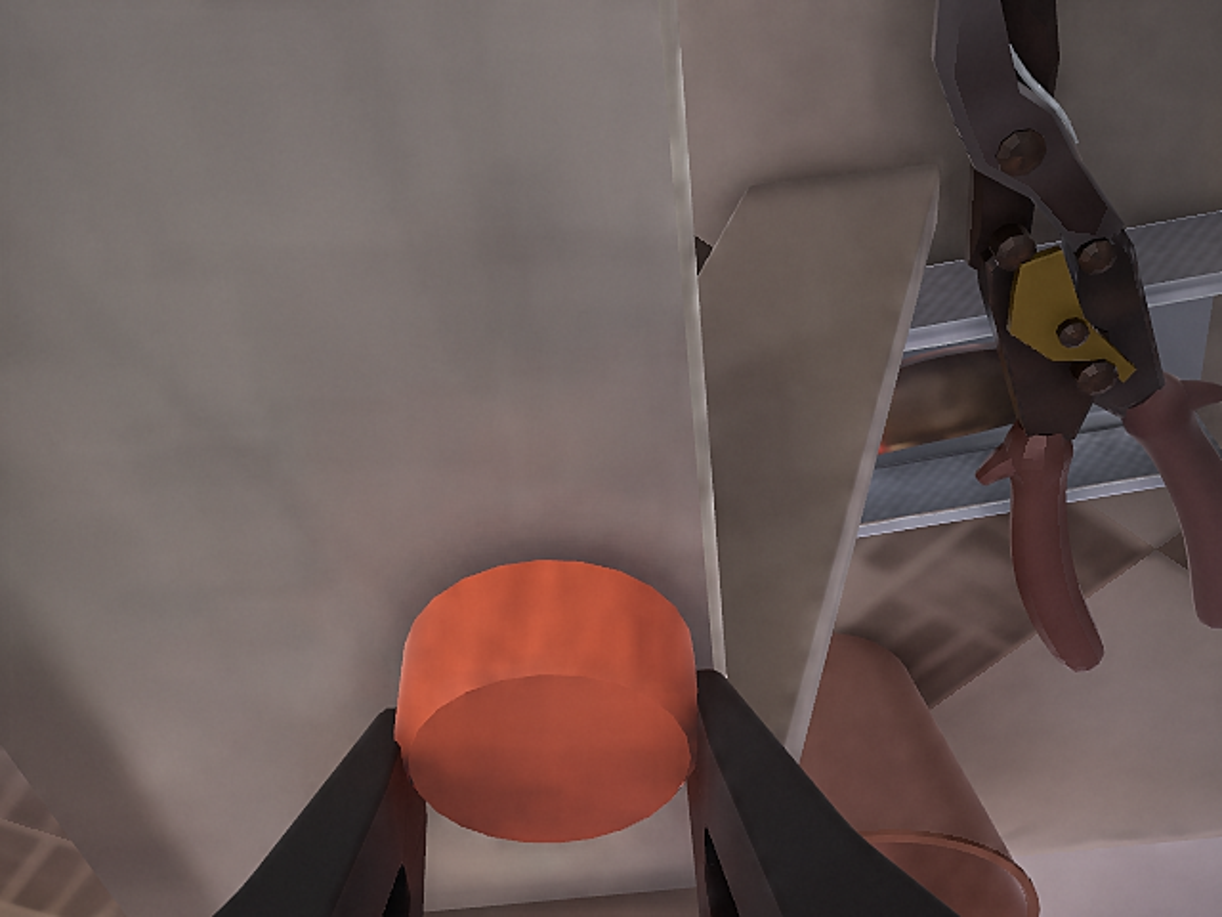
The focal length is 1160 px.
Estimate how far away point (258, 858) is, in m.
0.144
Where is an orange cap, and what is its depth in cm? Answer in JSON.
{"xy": [548, 746], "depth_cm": 10.3}
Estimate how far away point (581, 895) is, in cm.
15.2
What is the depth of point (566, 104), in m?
0.084
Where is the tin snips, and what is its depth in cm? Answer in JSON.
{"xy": [1089, 295], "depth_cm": 30.5}
